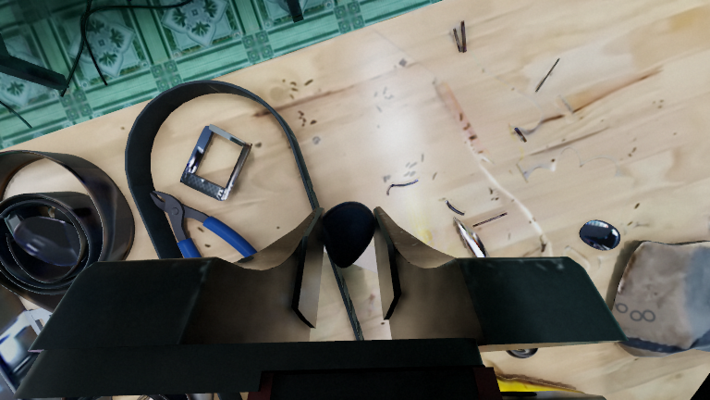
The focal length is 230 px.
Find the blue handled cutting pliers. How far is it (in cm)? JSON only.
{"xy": [174, 204], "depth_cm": 20.7}
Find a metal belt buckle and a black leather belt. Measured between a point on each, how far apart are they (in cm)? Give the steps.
Metal belt buckle: pixel (196, 157), depth ~ 20.6 cm
Black leather belt: pixel (153, 112), depth ~ 19.4 cm
Gap across the image ~ 4.5 cm
Depth gap = 20.6 - 19.4 = 1.2 cm
Distance = sqrt(gap across the image**2 + depth gap**2) = sqrt(4.5**2 + 1.2**2) = 4.7 cm
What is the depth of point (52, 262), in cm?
18.7
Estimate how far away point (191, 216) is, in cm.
21.2
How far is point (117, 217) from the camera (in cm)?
20.2
